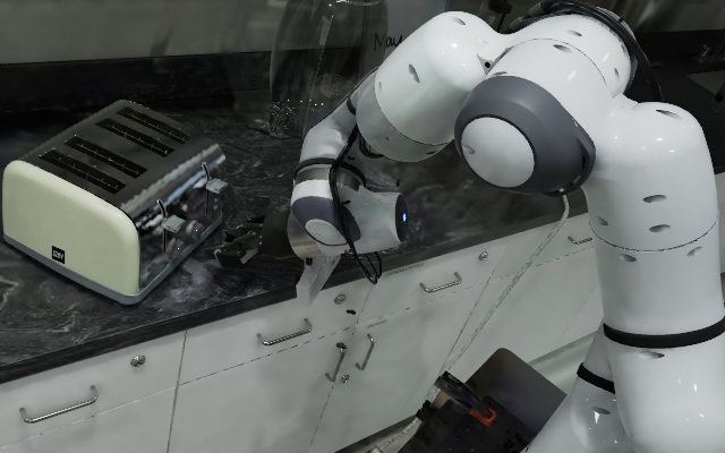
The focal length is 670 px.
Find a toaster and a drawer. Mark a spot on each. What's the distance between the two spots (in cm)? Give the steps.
Toaster: pixel (73, 219), depth ≈ 96.6 cm
Drawer: pixel (54, 400), depth ≈ 102.6 cm
Difference across the image ≈ 28.0 cm
Depth difference = 102.6 - 96.6 = 6.0 cm
Straight-line distance = √(difference across the image² + depth difference²) = √(28.0² + 6.0²) = 28.6 cm
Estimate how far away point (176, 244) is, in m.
1.07
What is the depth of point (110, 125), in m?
1.10
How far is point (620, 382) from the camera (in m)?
0.67
